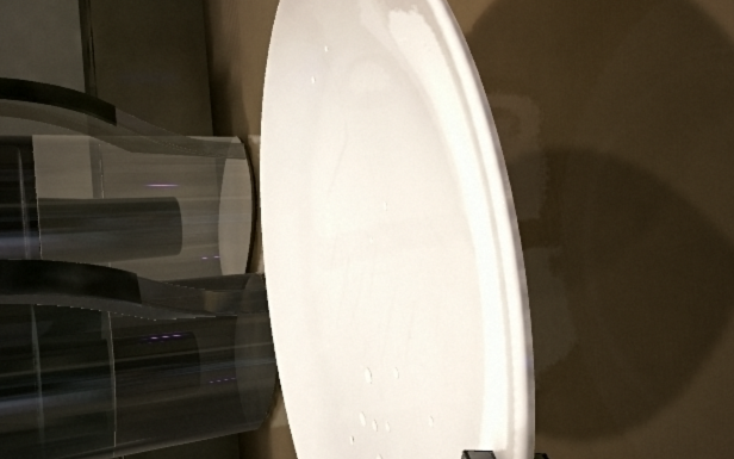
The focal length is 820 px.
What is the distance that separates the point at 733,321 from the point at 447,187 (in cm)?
7.8

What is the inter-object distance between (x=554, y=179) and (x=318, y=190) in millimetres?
80

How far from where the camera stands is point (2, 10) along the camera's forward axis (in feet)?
2.37

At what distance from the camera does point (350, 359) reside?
27.1 cm

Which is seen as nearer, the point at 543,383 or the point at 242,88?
the point at 543,383

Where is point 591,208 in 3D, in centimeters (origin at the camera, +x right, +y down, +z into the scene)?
(6.7, -0.6, 24.7)

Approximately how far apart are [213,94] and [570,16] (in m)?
0.54

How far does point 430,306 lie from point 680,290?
0.07 meters

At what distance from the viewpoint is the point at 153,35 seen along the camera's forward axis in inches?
29.52

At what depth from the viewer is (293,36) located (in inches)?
10.53

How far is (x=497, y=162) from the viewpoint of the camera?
0.14 meters

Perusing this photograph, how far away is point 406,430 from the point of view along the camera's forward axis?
8.99 inches

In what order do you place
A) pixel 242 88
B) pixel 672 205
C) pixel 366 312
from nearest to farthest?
pixel 672 205
pixel 366 312
pixel 242 88

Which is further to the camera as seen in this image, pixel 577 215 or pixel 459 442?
pixel 577 215

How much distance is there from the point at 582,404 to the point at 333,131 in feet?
0.38

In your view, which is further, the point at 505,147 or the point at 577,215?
the point at 505,147

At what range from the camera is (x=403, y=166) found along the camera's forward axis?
21.2cm

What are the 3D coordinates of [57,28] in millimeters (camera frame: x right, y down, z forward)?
(-278, -181, 739)

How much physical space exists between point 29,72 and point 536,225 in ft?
1.94

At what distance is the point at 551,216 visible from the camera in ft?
0.88

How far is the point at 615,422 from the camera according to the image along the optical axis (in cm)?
24.4

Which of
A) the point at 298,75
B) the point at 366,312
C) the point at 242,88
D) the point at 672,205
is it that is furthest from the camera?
the point at 242,88

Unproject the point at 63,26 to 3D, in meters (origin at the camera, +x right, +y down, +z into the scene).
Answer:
(-0.273, -0.182, 0.741)
